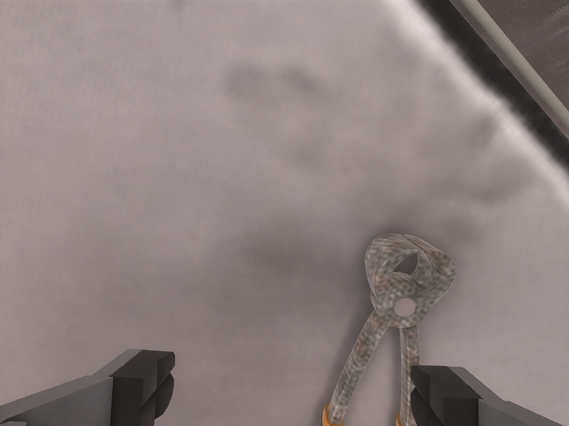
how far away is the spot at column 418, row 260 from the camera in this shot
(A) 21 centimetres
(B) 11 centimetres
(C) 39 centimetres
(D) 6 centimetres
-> B
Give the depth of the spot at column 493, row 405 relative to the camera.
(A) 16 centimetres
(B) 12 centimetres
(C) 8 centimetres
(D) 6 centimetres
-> D
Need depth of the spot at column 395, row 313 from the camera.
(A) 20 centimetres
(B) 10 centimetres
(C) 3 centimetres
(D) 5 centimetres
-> B
